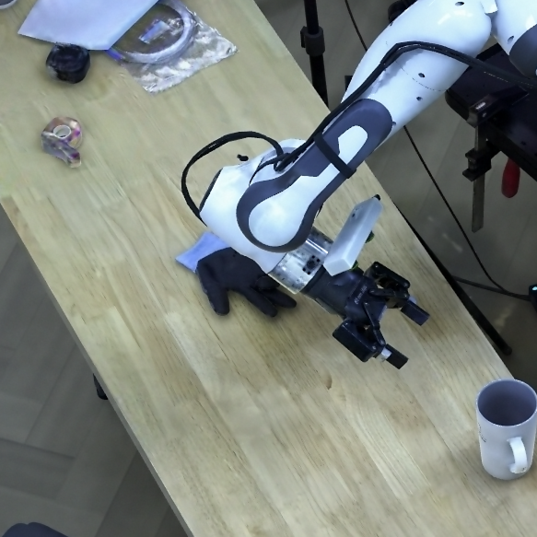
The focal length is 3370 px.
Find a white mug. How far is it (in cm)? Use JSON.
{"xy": [507, 430], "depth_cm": 451.0}
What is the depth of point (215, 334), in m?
4.805
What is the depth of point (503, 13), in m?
4.220
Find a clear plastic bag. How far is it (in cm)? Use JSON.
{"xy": [159, 33], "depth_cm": 518.8}
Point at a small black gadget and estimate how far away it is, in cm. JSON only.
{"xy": [67, 66], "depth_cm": 512.8}
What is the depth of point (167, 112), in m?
5.097
